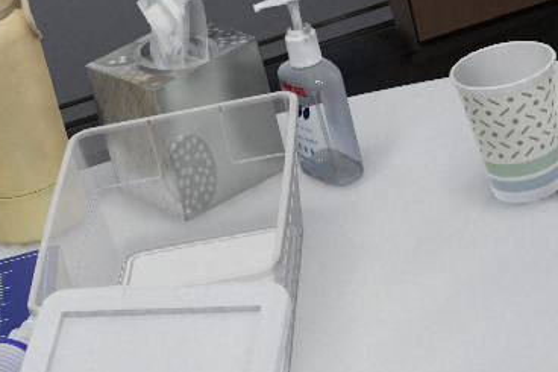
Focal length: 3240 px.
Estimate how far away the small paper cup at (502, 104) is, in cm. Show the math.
Actual span ≈ 13.3 cm
Edges: (501, 42), (506, 201)
Span in the image = √((506 - 501)² + (201 - 42)²) = 159 px
Depth = focal length × actual span / span in the image = 3240 × 13.3 / 159 = 271.0 cm
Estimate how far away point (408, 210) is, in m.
2.73
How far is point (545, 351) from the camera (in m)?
2.46
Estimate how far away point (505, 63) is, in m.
2.71
